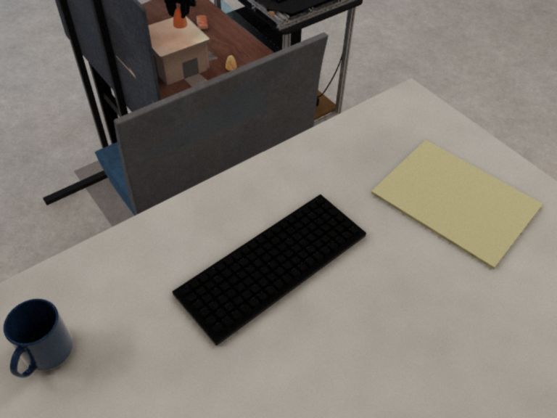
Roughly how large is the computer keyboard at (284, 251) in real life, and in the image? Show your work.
True size ≈ 35.4 cm
Edge pixels: (193, 319), (340, 211)
Apparent size = sqrt((340 - 193)^2 + (319 - 211)^2) = 182 px
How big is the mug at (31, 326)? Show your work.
True size ≈ 11.5 cm
Edge pixels: (24, 302), (46, 370)
Apparent size = sqrt((46 - 24)^2 + (370 - 302)^2) = 71 px
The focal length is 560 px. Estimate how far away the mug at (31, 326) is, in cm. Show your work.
Distance from the camera = focal length * true size / apparent size = 560 * 11.5 / 71 = 90.7 cm
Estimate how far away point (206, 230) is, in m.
1.088
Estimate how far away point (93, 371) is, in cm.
90.0
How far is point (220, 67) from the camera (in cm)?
154.6
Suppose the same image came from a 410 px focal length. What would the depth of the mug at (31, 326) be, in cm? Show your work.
Distance from the camera = focal length * true size / apparent size = 410 * 11.5 / 71 = 66.4 cm
